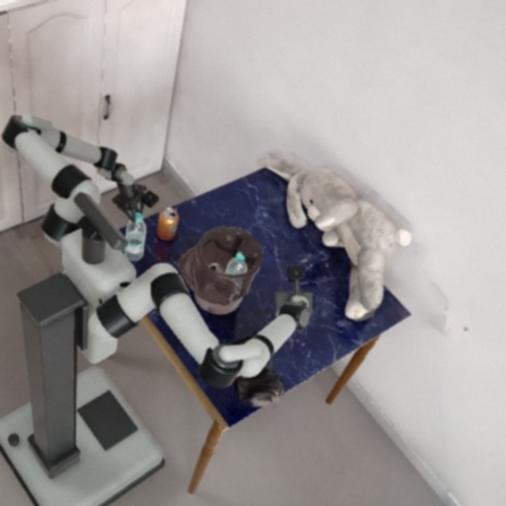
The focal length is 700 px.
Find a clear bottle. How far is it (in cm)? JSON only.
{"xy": [135, 251], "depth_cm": 235.5}
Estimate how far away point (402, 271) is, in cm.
257.3
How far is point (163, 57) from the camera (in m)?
3.12
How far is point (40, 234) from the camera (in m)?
3.37
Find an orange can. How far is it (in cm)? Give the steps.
Position in the image: (169, 217)
Opposite edges: (165, 240), (170, 207)
Size in pixels = √((170 - 165)² + (240 - 207)²) = 33 px
Real size ≈ 11.9 cm
Depth = focal length · real size / size in pixels = 700 · 11.9 / 33 = 252.4 cm
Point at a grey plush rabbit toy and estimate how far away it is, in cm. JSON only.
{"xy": [357, 221], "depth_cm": 243.6}
